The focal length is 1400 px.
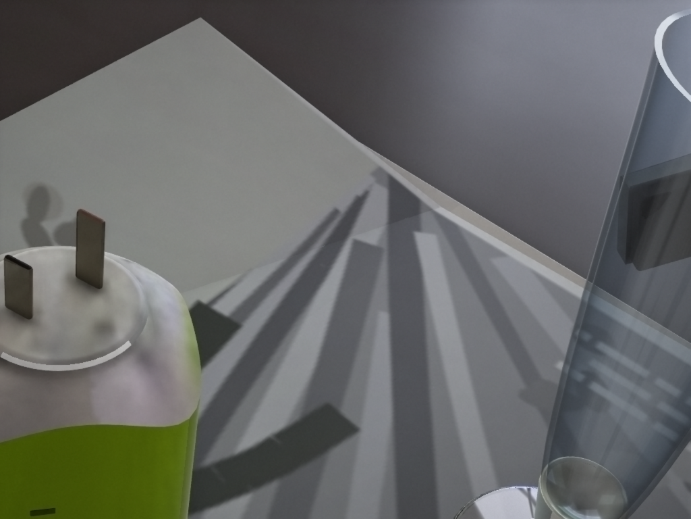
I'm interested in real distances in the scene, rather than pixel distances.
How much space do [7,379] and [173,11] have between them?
0.930ft

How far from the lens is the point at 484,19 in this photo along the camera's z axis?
55.7 centimetres

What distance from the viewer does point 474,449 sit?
1.227 ft

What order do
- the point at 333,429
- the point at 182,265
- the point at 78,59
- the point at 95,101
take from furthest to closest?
the point at 78,59 > the point at 95,101 > the point at 182,265 > the point at 333,429

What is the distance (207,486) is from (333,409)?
4.4cm

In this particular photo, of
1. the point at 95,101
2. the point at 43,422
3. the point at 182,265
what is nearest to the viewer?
the point at 43,422

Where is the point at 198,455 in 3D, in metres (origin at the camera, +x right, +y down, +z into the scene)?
(-0.038, 0.050, 0.359)

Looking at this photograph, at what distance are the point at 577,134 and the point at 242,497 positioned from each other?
0.22 metres

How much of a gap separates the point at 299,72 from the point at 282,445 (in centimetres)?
18.6

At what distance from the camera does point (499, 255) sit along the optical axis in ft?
1.43

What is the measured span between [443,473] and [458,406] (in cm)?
2.5

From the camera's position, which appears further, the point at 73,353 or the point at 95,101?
the point at 95,101

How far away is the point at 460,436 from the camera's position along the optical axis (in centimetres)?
37.7

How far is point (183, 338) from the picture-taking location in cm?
29.1

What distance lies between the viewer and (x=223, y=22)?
529mm

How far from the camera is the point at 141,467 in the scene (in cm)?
28.5

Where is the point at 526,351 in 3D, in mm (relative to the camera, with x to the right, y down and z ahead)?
(52, 27, 405)

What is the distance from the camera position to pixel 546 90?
525 millimetres

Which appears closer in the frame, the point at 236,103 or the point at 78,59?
the point at 236,103

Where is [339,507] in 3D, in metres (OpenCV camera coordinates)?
(-0.001, 0.062, 0.353)

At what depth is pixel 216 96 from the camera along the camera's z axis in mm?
455

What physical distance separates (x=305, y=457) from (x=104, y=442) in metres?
0.10

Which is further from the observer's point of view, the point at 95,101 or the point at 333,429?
the point at 95,101
